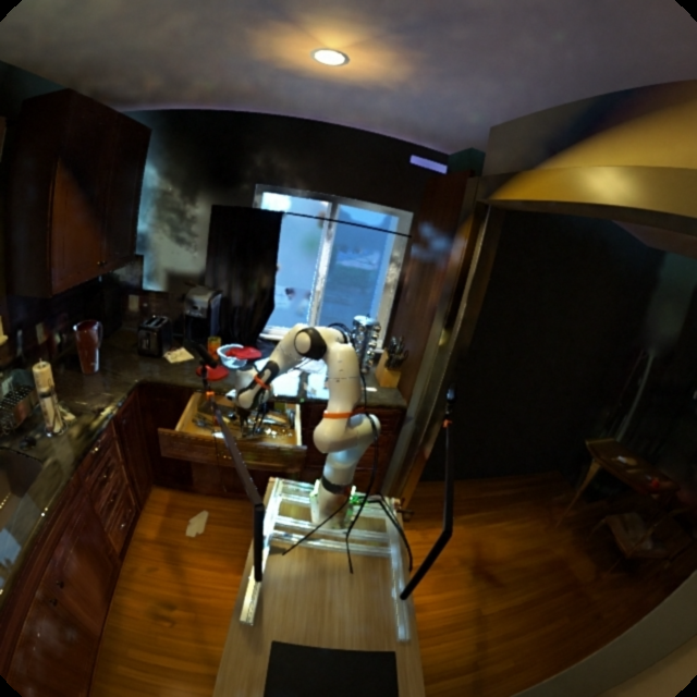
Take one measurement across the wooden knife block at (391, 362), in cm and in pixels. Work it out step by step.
Physical size ≈ 32.9 cm
Endpoints: (383, 386), (401, 335)
Apparent size = √((401 − 383)² + (386 − 335)²) = 54 px
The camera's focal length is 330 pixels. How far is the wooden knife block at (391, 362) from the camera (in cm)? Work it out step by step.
Distance = focal length × physical size ÷ apparent size = 330 × 32.9 ÷ 54 = 201.1 cm
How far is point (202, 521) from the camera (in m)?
1.736
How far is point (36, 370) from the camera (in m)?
0.820
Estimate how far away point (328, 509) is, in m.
1.074
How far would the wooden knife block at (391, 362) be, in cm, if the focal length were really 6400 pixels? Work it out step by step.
Distance = focal length × physical size ÷ apparent size = 6400 × 32.9 ÷ 54 = 3899.3 cm
